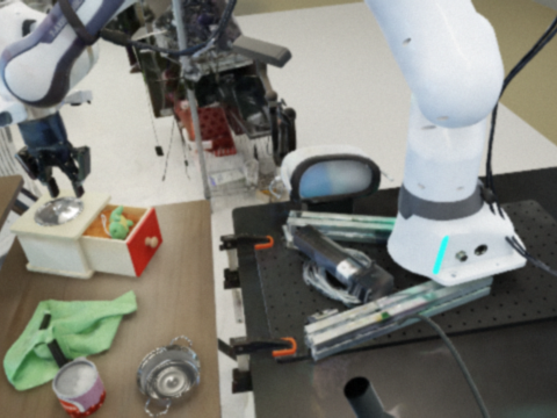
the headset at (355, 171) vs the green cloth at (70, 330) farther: the headset
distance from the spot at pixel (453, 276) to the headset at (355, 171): 0.29 m
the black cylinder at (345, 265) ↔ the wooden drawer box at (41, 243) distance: 0.59 m
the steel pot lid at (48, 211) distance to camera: 0.99 m
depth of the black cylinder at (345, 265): 0.87 m
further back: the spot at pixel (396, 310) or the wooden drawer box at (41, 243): the wooden drawer box at (41, 243)
